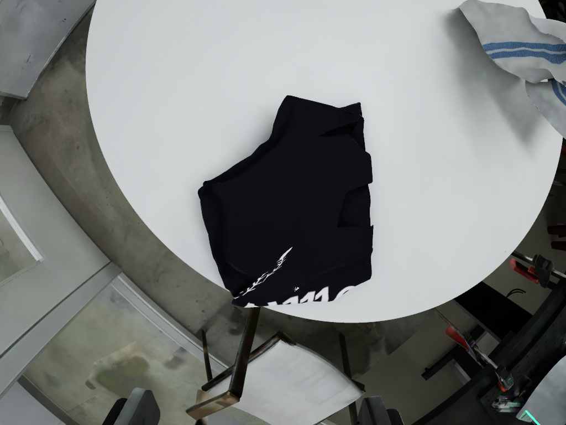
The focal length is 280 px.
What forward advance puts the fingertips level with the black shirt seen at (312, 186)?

Approx. 7.7 in.

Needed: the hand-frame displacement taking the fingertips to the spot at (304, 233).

1.3 in to the right, 0.4 in up and 7.5 in forward.

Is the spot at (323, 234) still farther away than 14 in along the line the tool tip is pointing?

No.

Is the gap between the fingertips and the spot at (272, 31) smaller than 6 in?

No.

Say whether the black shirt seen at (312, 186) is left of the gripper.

No.

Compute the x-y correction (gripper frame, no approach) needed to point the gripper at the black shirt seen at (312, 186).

1.6 in to the right and 2.3 in up.

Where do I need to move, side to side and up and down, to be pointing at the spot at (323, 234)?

2.2 in to the right and 0.2 in up.

